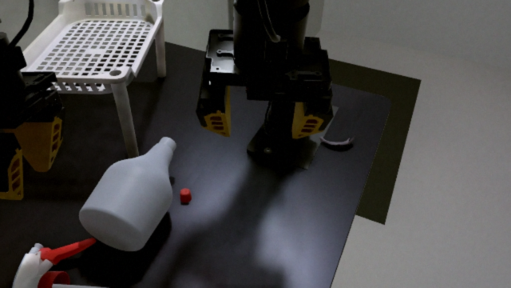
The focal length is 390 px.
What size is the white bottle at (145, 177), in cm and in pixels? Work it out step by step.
Physical span: about 16.2 cm
Edges: (102, 242), (171, 138)
Span in pixels = sqrt((171 - 102)^2 + (242 - 138)^2) = 125 px
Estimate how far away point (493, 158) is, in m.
1.691
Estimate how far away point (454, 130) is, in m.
1.837
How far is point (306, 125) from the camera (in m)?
0.367
